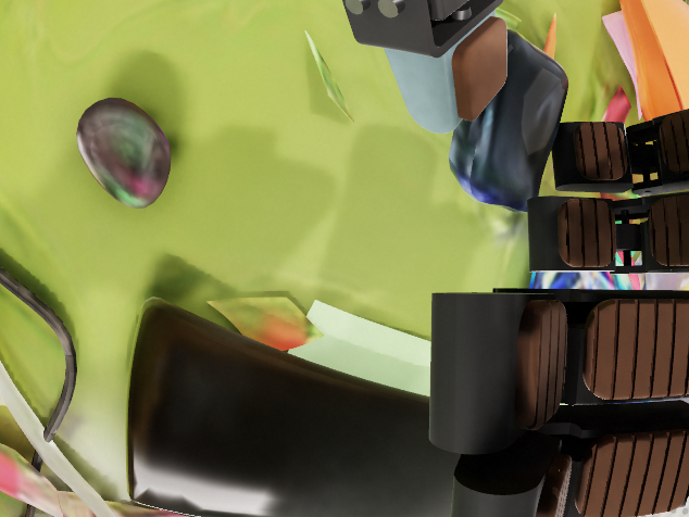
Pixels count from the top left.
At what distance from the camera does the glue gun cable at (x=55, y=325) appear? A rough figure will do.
0.10 metres

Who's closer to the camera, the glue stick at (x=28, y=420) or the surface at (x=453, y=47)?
The surface at (x=453, y=47)

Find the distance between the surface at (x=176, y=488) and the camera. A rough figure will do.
0.12 metres

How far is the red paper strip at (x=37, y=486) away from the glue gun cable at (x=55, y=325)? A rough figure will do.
0.07 metres

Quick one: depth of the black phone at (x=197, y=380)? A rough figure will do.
0.11 metres

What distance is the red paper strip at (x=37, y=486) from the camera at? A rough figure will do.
0.10 metres

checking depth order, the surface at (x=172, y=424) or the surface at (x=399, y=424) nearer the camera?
The surface at (x=172, y=424)

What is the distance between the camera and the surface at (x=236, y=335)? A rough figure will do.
0.11 metres

